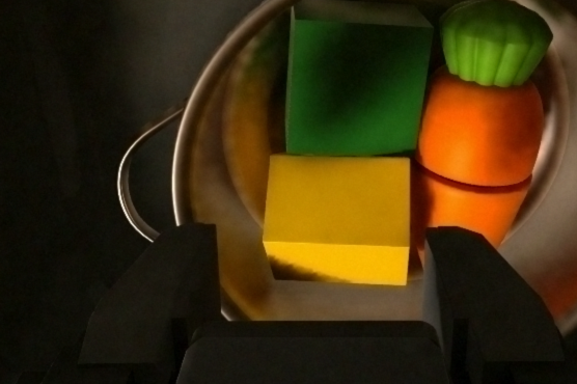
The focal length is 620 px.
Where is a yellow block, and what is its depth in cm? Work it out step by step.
Location: (367, 226)
Endpoints: (264, 215), (409, 221)
Span in pixels = √((409 − 264)² + (221 − 215)²) = 145 px
Actual span ≈ 4.0 cm
Distance from the camera = focal length × actual span / span in pixels = 620 × 4.0 / 145 = 17.1 cm
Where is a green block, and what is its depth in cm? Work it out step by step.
Location: (339, 50)
Endpoints: (354, 155), (363, 2)
Span in pixels = √((363 − 354)² + (155 − 2)²) = 153 px
Actual span ≈ 4.4 cm
Distance from the camera = focal length × actual span / span in pixels = 620 × 4.4 / 153 = 17.8 cm
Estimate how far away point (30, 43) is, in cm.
18.4
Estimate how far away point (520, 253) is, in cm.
19.9
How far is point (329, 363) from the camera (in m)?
0.06
